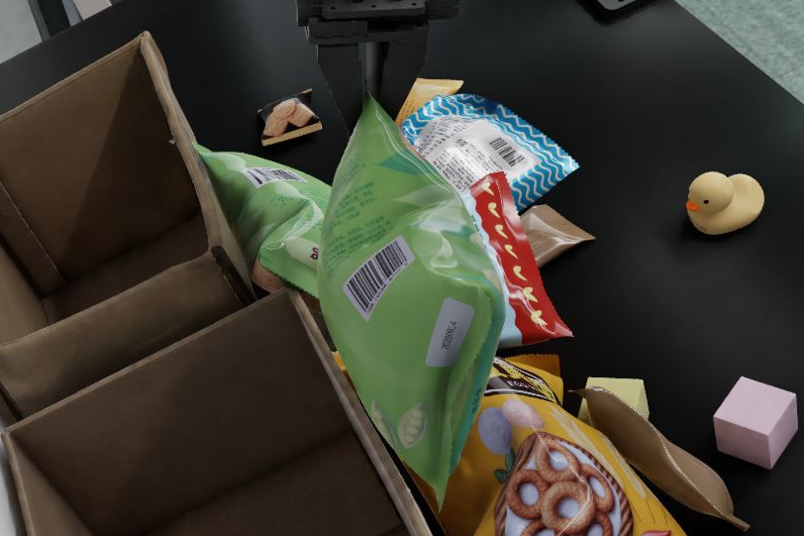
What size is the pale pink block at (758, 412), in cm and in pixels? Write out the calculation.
Actual span ≈ 4.8 cm
Opposite edges: (742, 459), (769, 385)
Apparent span = √((769 - 742)² + (459 - 385)²) = 79 px
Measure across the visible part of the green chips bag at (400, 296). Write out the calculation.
Actual span ≈ 8.7 cm
Opposite edges: (328, 331), (488, 255)
Apparent span = √((488 - 328)² + (331 - 255)²) = 177 px
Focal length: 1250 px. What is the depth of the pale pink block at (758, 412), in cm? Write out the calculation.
Depth = focal length · actual span / apparent span = 1250 · 4.8 / 79 = 75.9 cm
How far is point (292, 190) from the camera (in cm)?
82.6
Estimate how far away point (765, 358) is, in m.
0.81
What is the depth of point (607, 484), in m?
0.69
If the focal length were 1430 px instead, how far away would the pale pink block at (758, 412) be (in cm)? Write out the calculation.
Depth = focal length · actual span / apparent span = 1430 · 4.8 / 79 = 86.9 cm
